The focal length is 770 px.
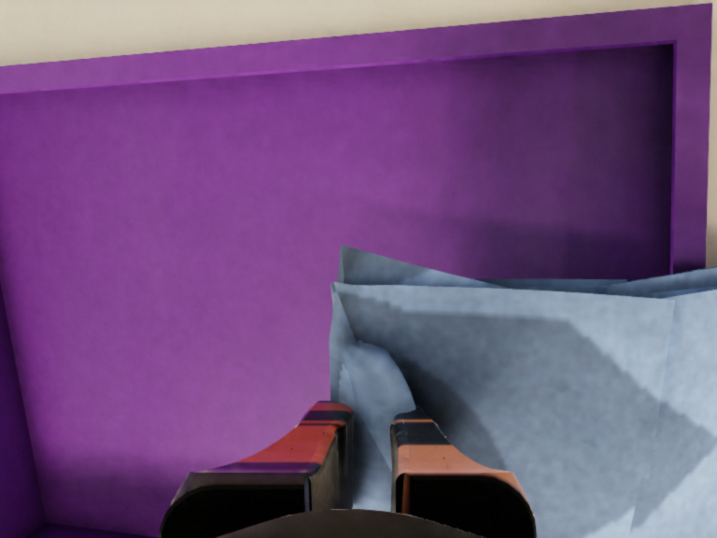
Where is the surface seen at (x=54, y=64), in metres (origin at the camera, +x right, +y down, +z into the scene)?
(-0.096, -0.065, 0.252)

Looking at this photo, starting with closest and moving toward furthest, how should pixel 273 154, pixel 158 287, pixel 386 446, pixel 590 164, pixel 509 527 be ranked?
1. pixel 509 527
2. pixel 386 446
3. pixel 590 164
4. pixel 273 154
5. pixel 158 287

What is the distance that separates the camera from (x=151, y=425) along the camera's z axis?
0.320m

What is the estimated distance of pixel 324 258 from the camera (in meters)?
0.274

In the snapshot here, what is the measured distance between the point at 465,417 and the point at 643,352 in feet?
0.144

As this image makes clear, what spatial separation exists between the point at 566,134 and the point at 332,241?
87 mm

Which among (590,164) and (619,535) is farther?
(590,164)

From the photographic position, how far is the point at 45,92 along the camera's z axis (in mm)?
299

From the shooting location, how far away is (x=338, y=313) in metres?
0.181

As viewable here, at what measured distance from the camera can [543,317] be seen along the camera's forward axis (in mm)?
174

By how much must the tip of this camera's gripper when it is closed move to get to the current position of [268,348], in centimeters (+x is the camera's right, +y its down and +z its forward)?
(-3.8, -1.3, 10.2)

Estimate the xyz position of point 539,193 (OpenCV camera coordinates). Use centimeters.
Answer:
(5.7, -2.4, 24.2)

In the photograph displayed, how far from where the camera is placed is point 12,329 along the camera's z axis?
1.094 feet

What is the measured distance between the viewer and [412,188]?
0.841 ft

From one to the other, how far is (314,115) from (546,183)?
81mm

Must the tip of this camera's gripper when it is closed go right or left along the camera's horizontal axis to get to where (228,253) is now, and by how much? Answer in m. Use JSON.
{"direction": "left", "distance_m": 0.052}

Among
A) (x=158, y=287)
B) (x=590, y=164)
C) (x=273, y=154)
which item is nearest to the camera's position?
(x=590, y=164)

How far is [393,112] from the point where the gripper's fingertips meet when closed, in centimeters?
11.4

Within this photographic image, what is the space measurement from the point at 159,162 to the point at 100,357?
8.7 cm

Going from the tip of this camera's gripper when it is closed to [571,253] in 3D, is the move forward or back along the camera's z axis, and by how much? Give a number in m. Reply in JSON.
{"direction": "forward", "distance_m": 0.054}

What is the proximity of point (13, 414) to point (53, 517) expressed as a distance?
5.3cm

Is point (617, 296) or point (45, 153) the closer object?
point (617, 296)

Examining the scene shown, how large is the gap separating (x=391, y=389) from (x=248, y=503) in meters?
0.063

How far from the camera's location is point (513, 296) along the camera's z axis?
0.175 meters

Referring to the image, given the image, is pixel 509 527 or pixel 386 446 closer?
pixel 509 527

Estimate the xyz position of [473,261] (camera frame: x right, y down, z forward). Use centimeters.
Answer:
(3.8, -0.3, 25.5)

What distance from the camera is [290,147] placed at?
10.56 inches
